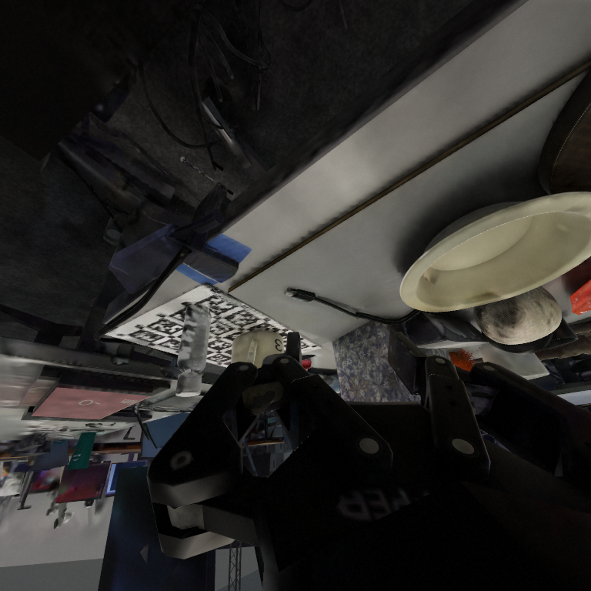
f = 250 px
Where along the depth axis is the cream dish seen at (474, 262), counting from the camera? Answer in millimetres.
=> About 269 millimetres
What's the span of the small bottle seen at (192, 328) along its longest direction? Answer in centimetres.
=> About 8.0 centimetres
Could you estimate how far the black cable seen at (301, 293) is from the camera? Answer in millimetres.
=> About 285 millimetres
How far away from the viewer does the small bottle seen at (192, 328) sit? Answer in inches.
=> About 11.6 inches
